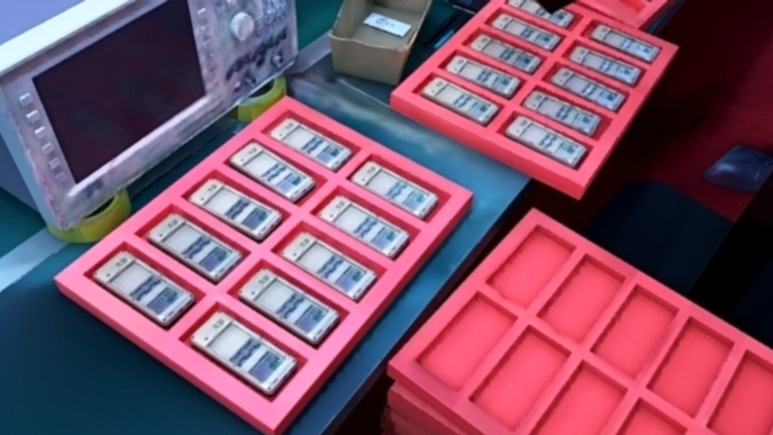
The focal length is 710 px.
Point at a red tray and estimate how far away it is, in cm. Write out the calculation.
Location: (509, 112)
Opposite edges: (452, 37), (630, 124)
Apparent size = √((630 − 452)² + (124 − 37)²) = 198 px
Physical size ≈ 31.7 cm
Depth = focal length × physical size / apparent size = 710 × 31.7 / 198 = 113.7 cm
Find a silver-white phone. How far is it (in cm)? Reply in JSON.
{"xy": [312, 262], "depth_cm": 84.3}
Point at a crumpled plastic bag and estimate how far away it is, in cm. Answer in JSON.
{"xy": [738, 160], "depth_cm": 207.3}
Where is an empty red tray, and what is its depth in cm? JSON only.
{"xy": [516, 342], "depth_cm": 84.6}
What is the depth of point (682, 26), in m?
2.556
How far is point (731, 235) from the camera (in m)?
1.194
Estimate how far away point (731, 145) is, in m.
2.166
